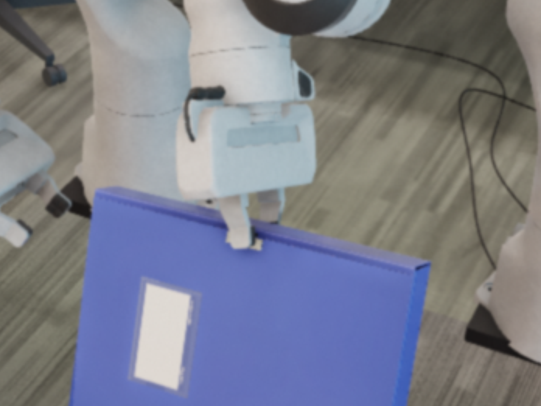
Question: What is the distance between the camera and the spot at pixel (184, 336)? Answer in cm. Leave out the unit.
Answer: 120.3

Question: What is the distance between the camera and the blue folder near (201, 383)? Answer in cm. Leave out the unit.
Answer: 120.0

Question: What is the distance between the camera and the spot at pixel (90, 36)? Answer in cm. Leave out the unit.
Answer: 144.4

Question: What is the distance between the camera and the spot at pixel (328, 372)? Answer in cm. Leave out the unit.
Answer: 114.2

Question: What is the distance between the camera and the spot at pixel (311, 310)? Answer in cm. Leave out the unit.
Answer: 114.4

